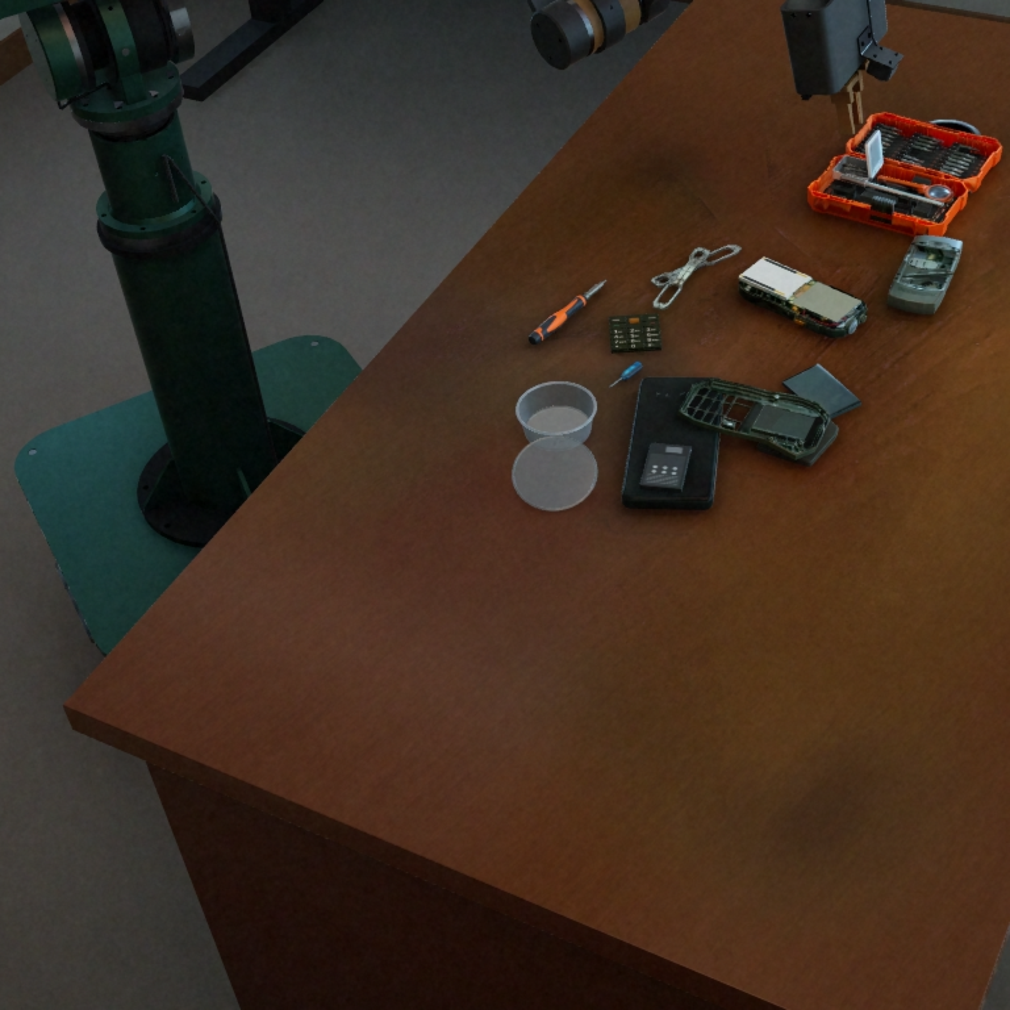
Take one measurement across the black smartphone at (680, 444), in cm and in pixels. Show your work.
True span ≈ 7.7 cm
Endpoints: (629, 439), (719, 448)
Apparent span = √((719 − 629)² + (448 − 439)²) = 90 px
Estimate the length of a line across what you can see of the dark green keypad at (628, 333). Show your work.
True span ≈ 4.7 cm
Endpoints: (610, 335), (660, 331)
Apparent span = √((660 − 610)² + (335 − 331)²) = 50 px
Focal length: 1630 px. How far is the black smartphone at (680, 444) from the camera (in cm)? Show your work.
Distance from the camera = focal length × true span / apparent span = 1630 × 7.7 / 90 = 139.5 cm
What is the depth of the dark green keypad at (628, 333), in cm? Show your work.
Distance from the camera = focal length × true span / apparent span = 1630 × 4.7 / 50 = 153.2 cm
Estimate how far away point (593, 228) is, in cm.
166.9
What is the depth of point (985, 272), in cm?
156.1
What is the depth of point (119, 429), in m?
2.297
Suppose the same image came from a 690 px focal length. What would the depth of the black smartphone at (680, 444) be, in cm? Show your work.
Distance from the camera = focal length × true span / apparent span = 690 × 7.7 / 90 = 59.0 cm
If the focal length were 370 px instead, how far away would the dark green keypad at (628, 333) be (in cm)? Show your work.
Distance from the camera = focal length × true span / apparent span = 370 × 4.7 / 50 = 34.8 cm
